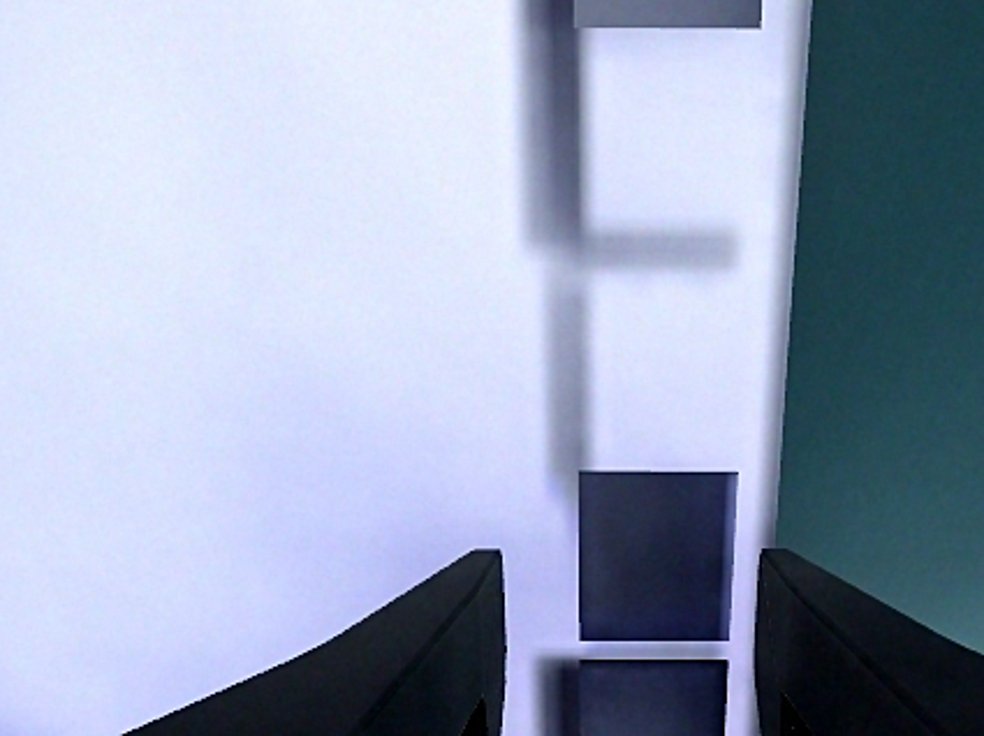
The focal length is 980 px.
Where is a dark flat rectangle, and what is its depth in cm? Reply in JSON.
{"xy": [686, 570], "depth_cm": 10.4}
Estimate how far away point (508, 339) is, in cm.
9.6
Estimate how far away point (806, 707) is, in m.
0.07
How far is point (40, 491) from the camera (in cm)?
10.1
